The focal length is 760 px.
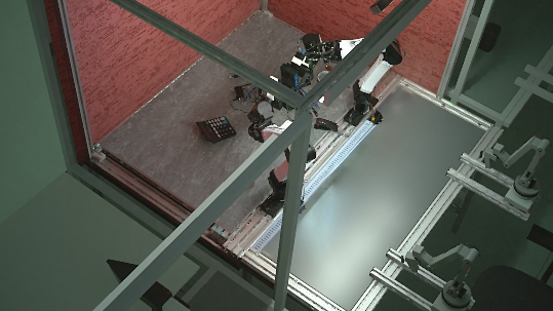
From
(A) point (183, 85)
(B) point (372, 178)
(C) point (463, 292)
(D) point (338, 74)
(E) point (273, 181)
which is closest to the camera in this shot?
(D) point (338, 74)

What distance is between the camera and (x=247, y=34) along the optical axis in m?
3.64

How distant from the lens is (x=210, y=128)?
3213 mm

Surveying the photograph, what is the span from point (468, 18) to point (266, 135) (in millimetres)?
985

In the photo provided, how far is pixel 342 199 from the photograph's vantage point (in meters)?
3.05

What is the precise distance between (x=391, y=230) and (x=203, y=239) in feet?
2.42

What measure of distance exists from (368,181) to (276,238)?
48.2 cm

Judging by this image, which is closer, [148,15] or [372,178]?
[148,15]

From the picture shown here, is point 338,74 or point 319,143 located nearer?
point 338,74

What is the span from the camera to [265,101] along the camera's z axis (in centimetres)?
283.0

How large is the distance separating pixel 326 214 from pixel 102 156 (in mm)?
959

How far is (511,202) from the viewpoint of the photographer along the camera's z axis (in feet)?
9.95

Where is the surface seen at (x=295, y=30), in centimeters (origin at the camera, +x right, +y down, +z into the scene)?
(9.7, -62.3, 376.1)

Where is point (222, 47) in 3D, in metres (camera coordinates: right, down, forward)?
(-0.257, -0.509, 3.570)

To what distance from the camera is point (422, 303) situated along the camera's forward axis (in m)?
2.74

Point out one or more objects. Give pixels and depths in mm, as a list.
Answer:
- black calculator (212, 130): 3207 mm

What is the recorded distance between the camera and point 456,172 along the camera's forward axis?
3.14m

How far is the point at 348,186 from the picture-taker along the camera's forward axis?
3092 mm
